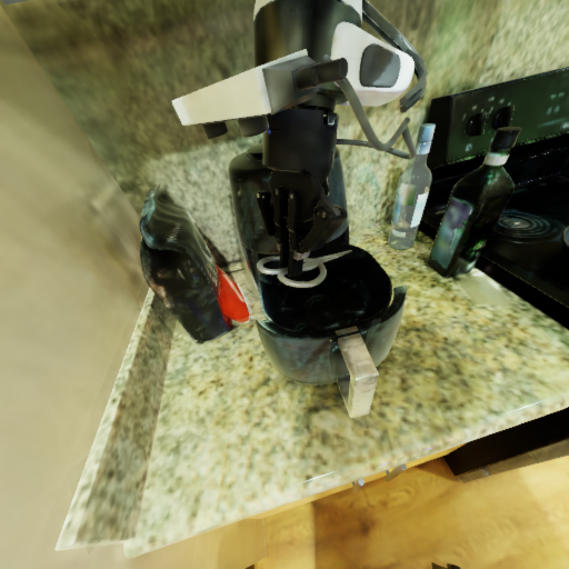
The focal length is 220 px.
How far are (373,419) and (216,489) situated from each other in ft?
0.877

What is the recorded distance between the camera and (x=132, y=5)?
37.6 centimetres

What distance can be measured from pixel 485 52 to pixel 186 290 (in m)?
0.916

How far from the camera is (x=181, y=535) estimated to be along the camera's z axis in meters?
0.305

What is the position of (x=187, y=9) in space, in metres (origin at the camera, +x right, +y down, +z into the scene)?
(-0.175, -0.495, 0.392)

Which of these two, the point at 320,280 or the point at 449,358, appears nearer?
the point at 320,280

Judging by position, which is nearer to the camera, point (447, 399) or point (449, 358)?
point (447, 399)

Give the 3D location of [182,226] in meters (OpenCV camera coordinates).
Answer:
(-0.218, -0.125, 0.467)

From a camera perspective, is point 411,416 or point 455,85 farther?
point 455,85

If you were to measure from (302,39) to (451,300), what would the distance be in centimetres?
55.3

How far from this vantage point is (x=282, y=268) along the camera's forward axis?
294mm

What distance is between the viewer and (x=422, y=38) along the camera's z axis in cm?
49.0

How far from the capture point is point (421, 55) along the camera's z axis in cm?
50.9

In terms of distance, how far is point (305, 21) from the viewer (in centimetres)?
15.0

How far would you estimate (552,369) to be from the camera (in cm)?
37.0

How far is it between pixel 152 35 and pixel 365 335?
25.37 inches

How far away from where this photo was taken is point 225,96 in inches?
5.25
